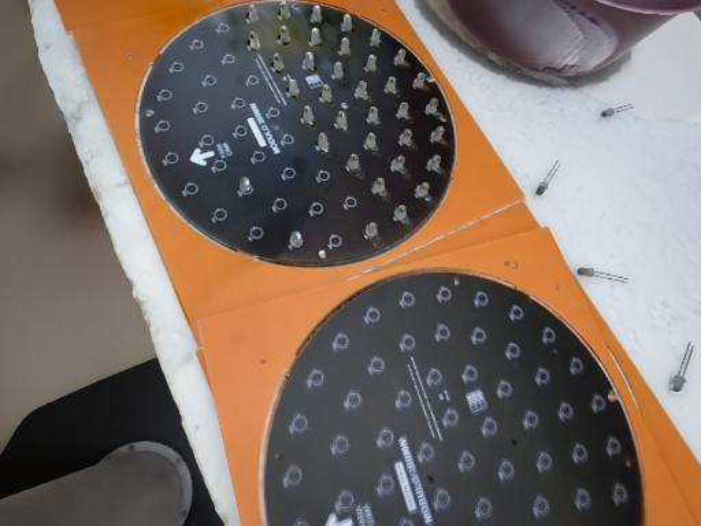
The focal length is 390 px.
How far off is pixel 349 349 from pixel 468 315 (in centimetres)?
6.8

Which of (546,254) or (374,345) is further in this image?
(546,254)

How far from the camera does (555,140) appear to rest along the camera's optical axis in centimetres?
27.2

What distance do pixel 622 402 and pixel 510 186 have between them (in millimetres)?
136

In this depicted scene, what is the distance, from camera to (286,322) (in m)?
0.20

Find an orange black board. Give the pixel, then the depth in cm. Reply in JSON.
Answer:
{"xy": [687, 484], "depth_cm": 20.6}

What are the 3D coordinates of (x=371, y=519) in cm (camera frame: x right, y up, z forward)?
(0.9, -11.3, 17.3)

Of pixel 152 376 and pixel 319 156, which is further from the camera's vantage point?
pixel 152 376

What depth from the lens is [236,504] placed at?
169 mm

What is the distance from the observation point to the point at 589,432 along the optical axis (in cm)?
20.3

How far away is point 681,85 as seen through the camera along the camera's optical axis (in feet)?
1.04

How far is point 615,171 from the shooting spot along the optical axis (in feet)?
0.89

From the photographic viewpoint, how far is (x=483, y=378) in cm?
20.3

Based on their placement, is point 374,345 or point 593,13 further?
point 593,13

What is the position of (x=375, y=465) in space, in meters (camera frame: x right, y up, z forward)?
(0.012, -0.092, 0.180)

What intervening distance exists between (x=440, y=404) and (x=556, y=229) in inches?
5.32

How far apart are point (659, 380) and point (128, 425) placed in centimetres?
93.2

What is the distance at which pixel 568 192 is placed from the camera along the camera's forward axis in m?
0.26
